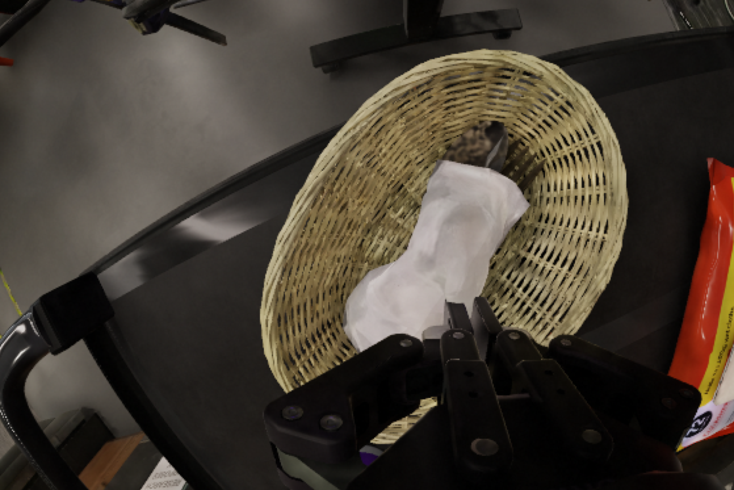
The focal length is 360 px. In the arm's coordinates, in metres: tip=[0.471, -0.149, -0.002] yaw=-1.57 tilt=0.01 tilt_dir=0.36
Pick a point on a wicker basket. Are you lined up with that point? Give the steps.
Wicker basket: pixel (439, 68)
Going straight down, the gripper lands at: (448, 273)
Error right in the image ≈ -0.017 m
Error up in the image ≈ 0.114 m
Image right, in the arm's axes = (cos(yaw), sin(yaw)) = (cos(-1.57), sin(-1.57)) = (0.001, -1.000)
Image up, in the arm's axes = (-sin(yaw), cos(yaw)) = (1.000, 0.001)
Move = error right × image right + error up × image up = -0.017 × (0.001, -1.000) + 0.114 × (1.000, 0.001) = (0.114, 0.017) m
Goal = tip + move = (0.471, -0.149) + (0.114, 0.017) = (0.585, -0.132) m
Length of the move = √(0.114² + 0.017²) = 0.115 m
Lined up (within 0.02 m)? 0.115 ≥ 0.02, so no
